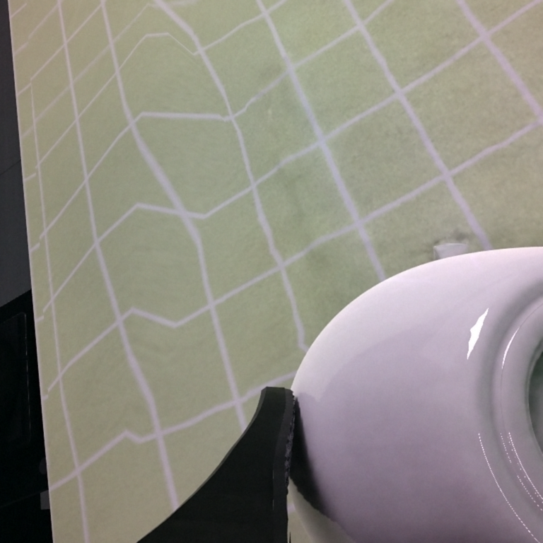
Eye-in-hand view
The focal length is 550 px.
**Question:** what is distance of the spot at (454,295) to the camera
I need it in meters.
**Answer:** Approx. 0.076 m

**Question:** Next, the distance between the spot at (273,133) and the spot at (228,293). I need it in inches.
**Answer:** Approx. 3.2 in

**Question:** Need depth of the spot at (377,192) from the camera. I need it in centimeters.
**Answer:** Approx. 22.9 cm

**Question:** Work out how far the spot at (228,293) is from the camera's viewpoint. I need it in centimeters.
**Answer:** Approx. 25.3 cm

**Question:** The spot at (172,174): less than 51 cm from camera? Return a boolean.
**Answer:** True

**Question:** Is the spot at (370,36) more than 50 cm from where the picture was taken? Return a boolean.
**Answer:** False

